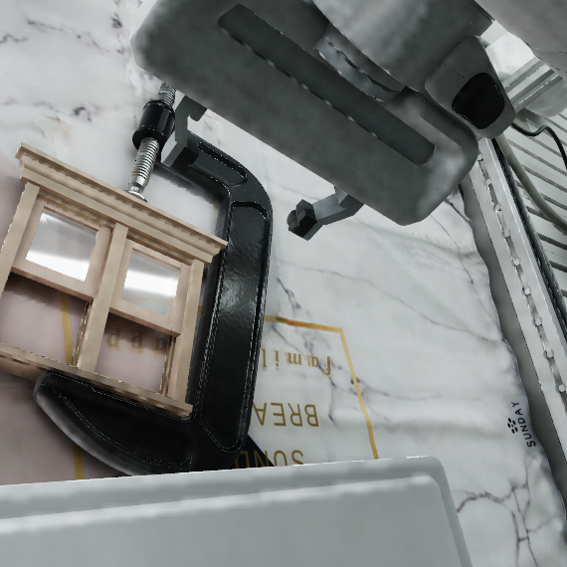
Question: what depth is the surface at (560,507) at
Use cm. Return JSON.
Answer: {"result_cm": 65.5}

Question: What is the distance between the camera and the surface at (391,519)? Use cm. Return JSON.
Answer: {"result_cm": 23.6}

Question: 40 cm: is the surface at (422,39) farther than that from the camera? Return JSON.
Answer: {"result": false}

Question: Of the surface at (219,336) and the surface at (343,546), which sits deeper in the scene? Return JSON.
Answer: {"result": "surface at (219,336)"}

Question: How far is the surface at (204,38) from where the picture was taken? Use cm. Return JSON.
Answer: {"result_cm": 31.3}

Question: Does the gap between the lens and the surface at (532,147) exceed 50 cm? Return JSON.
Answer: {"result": true}

